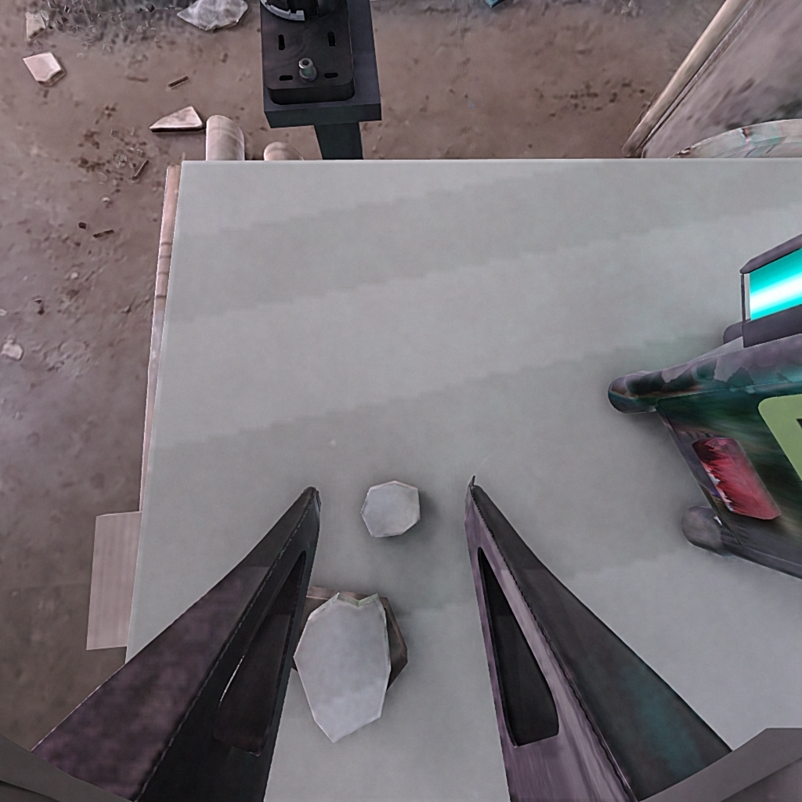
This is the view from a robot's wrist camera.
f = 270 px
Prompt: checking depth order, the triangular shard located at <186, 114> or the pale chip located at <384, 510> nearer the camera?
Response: pale chip

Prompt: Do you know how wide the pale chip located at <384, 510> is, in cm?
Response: 2.4

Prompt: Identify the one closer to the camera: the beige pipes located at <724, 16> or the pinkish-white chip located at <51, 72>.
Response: beige pipes

